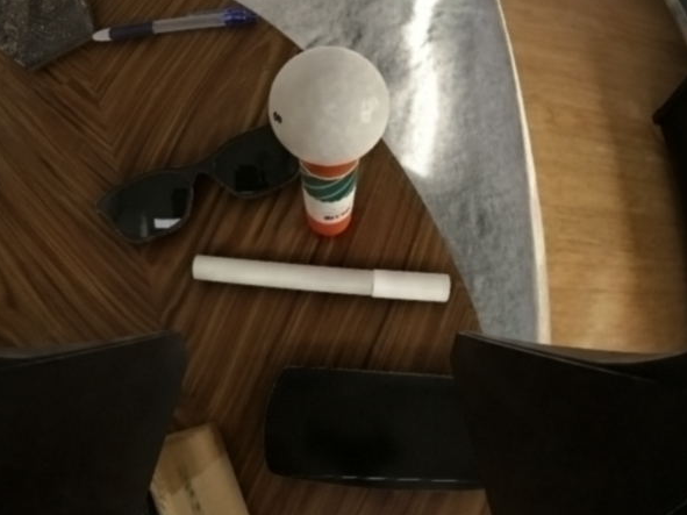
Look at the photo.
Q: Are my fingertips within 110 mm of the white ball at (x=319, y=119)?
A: yep
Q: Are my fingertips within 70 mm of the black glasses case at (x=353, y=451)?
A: nope
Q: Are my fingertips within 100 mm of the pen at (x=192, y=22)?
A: nope
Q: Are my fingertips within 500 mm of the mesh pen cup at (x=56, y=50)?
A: yep
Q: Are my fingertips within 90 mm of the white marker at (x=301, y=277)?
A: nope
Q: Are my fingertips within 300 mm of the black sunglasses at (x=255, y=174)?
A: yep
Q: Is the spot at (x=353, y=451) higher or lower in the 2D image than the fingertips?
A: lower
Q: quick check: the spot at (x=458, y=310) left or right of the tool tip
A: right
